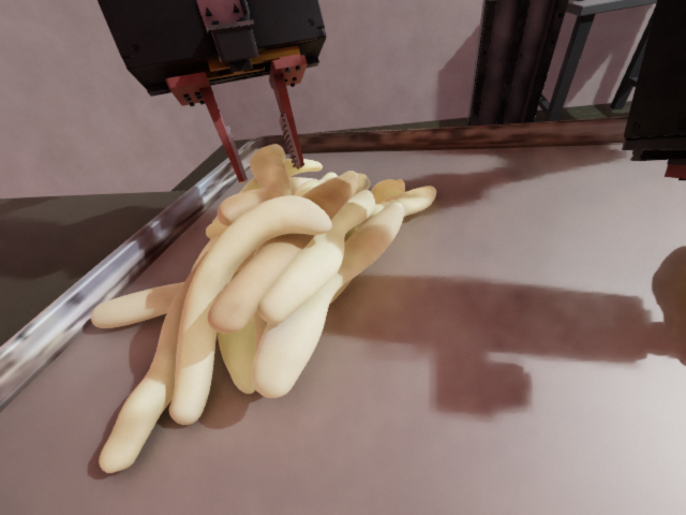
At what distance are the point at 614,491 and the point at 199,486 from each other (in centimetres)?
19.3

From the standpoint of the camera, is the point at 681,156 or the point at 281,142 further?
the point at 281,142

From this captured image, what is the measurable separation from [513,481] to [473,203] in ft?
0.714

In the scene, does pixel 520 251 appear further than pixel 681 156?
Yes

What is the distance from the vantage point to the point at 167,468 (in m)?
0.155

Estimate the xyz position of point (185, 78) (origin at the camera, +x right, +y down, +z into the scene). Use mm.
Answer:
(-108, -123, 193)

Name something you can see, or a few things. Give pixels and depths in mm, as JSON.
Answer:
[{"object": "elongated cream strip", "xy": [283, 356], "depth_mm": 142}]

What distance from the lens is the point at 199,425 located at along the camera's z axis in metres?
0.168

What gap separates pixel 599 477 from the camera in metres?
0.123

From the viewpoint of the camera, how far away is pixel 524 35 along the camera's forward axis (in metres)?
0.570

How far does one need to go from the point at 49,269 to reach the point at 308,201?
35.8cm

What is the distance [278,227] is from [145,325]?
16.3cm

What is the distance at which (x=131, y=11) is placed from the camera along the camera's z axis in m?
0.176

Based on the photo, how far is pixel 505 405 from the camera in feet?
0.487

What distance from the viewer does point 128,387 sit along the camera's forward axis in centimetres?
19.4

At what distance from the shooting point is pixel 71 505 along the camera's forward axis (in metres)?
0.150

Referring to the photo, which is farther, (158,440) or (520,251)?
(520,251)

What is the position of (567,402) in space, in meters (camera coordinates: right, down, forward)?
(0.116, 0.075, 0.145)
